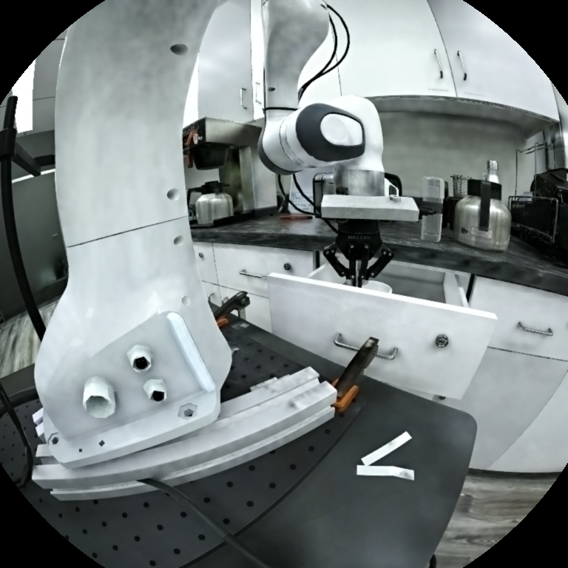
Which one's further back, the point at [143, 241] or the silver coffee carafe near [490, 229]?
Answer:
silver coffee carafe near [490, 229]
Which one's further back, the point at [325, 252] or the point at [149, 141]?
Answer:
point at [325, 252]
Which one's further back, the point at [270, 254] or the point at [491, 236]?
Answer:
point at [270, 254]
